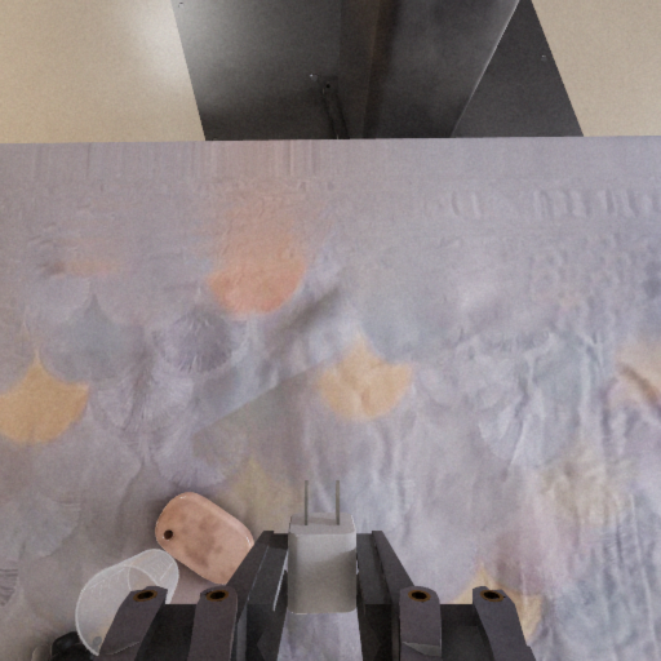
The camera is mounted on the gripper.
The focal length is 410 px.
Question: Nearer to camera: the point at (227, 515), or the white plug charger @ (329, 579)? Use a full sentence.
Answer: Comparing how far the point at (227, 515) and the white plug charger @ (329, 579) are from the camera, the nearer is the white plug charger @ (329, 579).

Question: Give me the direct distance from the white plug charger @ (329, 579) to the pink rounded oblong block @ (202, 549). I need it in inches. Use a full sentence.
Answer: The direct distance between the white plug charger @ (329, 579) and the pink rounded oblong block @ (202, 549) works out to 4.2in.

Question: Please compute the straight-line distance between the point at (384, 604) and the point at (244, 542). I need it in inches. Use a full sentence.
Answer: Between the point at (384, 604) and the point at (244, 542), the distance is 5.2in.

